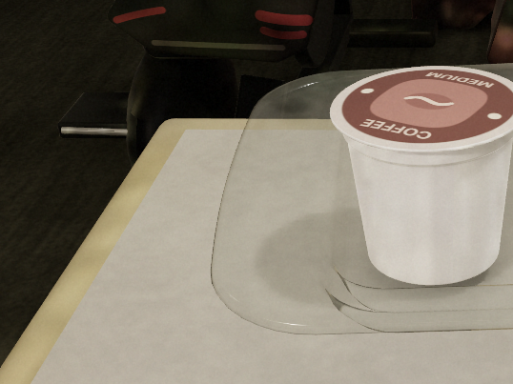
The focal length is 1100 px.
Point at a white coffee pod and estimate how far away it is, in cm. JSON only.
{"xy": [438, 159], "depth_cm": 26.3}
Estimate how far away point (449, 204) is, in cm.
27.3
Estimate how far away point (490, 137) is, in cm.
26.2
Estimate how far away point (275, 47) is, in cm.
147.5
